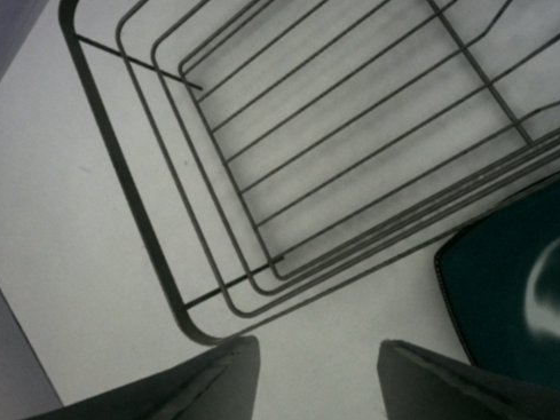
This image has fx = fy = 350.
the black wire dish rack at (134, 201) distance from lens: 21 cm
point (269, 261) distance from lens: 27 cm
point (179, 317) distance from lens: 20 cm
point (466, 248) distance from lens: 22 cm
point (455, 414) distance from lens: 5 cm
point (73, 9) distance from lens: 25 cm
